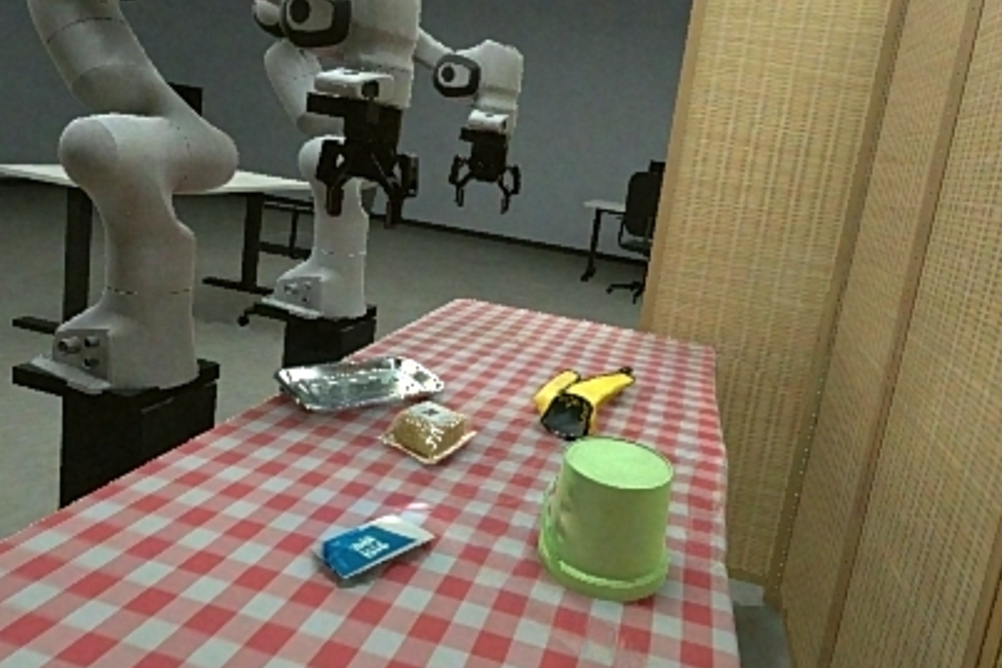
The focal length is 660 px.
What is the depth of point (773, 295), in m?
1.746
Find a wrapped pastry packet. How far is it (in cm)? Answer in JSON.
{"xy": [412, 432], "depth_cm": 91.2}
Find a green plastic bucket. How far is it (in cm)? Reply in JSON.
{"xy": [586, 512], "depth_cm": 68.0}
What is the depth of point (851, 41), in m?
1.630
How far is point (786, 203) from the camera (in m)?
1.709
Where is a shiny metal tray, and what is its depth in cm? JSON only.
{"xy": [387, 372], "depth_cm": 120.2}
